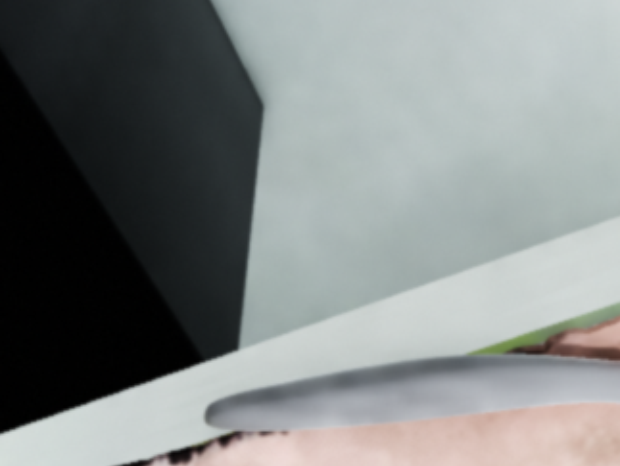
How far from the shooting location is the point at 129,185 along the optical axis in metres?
0.559

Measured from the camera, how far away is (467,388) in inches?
7.73

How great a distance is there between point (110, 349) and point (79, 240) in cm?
8.0

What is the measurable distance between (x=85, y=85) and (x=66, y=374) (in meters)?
0.179

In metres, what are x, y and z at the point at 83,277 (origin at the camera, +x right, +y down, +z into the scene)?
(-0.131, 0.026, 0.535)

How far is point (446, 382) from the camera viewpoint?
0.646 ft

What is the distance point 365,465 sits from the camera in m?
0.228

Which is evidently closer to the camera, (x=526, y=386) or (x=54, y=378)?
(x=526, y=386)

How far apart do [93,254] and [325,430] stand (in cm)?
33.2

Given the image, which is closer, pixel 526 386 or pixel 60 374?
pixel 526 386

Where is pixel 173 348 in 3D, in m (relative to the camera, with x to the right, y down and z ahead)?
(-0.083, 0.071, 0.564)

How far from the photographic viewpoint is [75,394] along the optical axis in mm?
583

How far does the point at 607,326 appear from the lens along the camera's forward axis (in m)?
0.206

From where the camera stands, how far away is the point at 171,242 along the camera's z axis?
0.591 m

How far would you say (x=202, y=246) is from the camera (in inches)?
25.31
